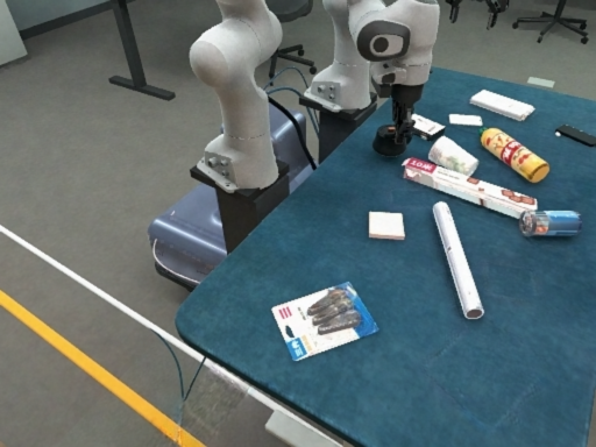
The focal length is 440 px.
Work out whether the white roll @ (x=467, y=279) or the white paper cups @ (x=447, y=147) is the more distant one.
Answer: white paper cups
Could you work out the distance between the white paper cups @ (x=447, y=147) and the black phone @ (x=586, y=139)? Answer in inches.
Answer: 18.2
Tell me the distance from the viewpoint to the black phone @ (x=586, y=139). Answer in inches.
Answer: 50.3
Depth of the white card @ (x=470, y=121) from the viewer? Answer in inches.
Answer: 54.0
Who is nearer to the camera, the flat white box @ (x=495, y=99) or the long white box @ (x=472, y=191)?
Answer: long white box
Between the flat white box @ (x=495, y=99) and the long white box @ (x=472, y=191), how far is it? Answer in inches.
Answer: 21.8
Find the depth of the yellow bottle @ (x=518, y=156). Answer in inches.
Answer: 45.1
